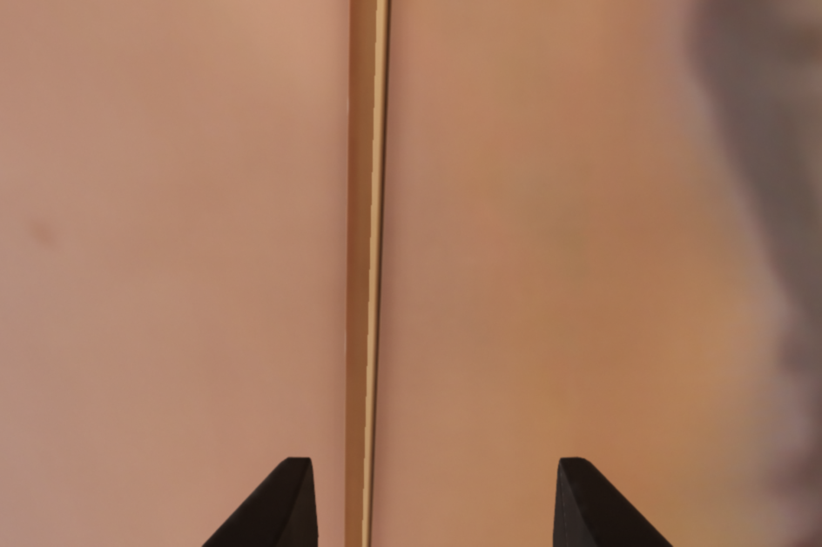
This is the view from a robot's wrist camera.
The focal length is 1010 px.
What's the left-right separation from the fingertips to the wooden chopstick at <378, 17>, in millimetres? Use signs: + is right. Answer: -8
What would it take, sideways and vertically, for the arm to point at the surface at <378, 190>, in millimetres? Positive means right and up. Answer: -8, +20
The surface at <350, 209> - right of the hand or not? True or false? Answer: False
am i left of the surface at <360, 117>
True or false? Answer: False
Along the direction of approach, how far does the wooden chopstick lie ahead of the tips, in millimetres? Answer: 38
How far does the hand have to reach forward to get level with the surface at <360, 117>, in millimetres? Answer: 38
